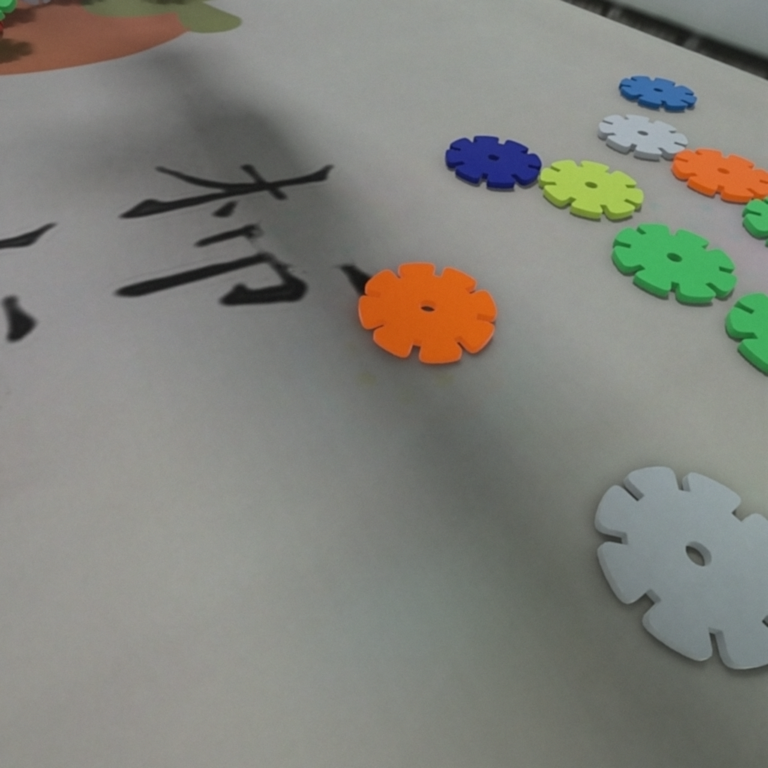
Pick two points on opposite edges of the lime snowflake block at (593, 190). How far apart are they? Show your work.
Actual span ~ 3.3 cm
Edges: (539, 177), (641, 202)
Apparent span = sqrt((641 - 539)**2 + (202 - 177)**2) = 105 px
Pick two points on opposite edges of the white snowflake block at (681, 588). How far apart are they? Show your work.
Actual span ~ 2.8 cm
Edges: (681, 490), (681, 653)
Apparent span = 653 - 490 = 163 px
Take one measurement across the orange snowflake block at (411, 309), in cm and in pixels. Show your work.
Actual span ~ 3.3 cm
Edges: (360, 299), (494, 326)
Apparent span = sqrt((494 - 360)**2 + (326 - 299)**2) = 137 px
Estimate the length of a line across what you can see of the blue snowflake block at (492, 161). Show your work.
Actual span ~ 3.2 cm
Edges: (445, 151), (539, 172)
Apparent span = sqrt((539 - 445)**2 + (172 - 151)**2) = 96 px
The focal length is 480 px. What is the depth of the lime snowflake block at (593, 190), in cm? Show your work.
Distance from the camera = focal length * actual span / apparent span = 480 * 3.3 / 105 = 15.1 cm
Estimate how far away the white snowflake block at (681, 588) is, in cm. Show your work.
Distance from the camera = focal length * actual span / apparent span = 480 * 2.8 / 163 = 8.2 cm
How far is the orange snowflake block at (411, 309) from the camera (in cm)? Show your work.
Distance from the camera = focal length * actual span / apparent span = 480 * 3.3 / 137 = 11.6 cm
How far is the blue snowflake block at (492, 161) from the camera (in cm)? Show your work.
Distance from the camera = focal length * actual span / apparent span = 480 * 3.2 / 96 = 16.0 cm
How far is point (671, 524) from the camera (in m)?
0.085
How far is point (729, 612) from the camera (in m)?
0.076
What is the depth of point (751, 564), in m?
0.081
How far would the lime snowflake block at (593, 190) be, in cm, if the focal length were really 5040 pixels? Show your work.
Distance from the camera = focal length * actual span / apparent span = 5040 * 3.3 / 105 = 158.4 cm
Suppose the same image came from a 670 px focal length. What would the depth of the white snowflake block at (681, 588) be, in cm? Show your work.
Distance from the camera = focal length * actual span / apparent span = 670 * 2.8 / 163 = 11.5 cm
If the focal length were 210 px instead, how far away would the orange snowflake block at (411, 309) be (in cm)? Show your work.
Distance from the camera = focal length * actual span / apparent span = 210 * 3.3 / 137 = 5.1 cm
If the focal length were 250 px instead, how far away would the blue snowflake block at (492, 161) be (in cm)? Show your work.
Distance from the camera = focal length * actual span / apparent span = 250 * 3.2 / 96 = 8.3 cm
